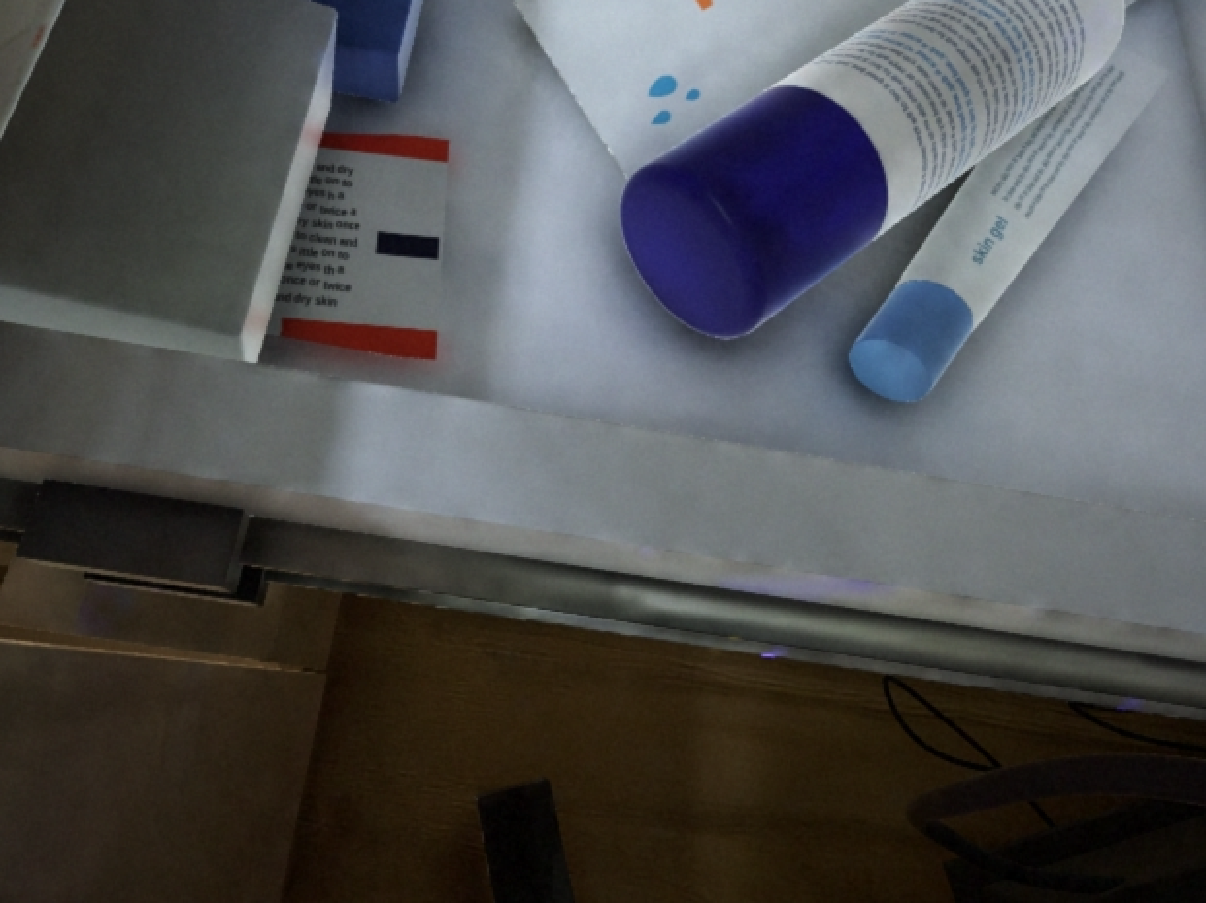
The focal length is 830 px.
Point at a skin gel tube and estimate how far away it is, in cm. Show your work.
Location: (1024, 173)
Opposite edges: (961, 186), (1038, 245)
Apparent span = √((1038 − 961)² + (245 − 186)²) = 97 px
Physical span ≈ 2.1 cm
Depth = focal length × physical span ÷ apparent span = 830 × 2.1 ÷ 97 = 18.0 cm
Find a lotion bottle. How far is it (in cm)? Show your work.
Location: (989, 78)
Opposite edges: (825, 54), (932, 197)
Apparent span = √((932 − 825)² + (197 − 54)²) = 179 px
Physical span ≈ 3.6 cm
Depth = focal length × physical span ÷ apparent span = 830 × 3.6 ÷ 179 = 16.7 cm
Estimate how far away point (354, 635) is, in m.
0.800
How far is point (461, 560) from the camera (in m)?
0.124
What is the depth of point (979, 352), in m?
0.181
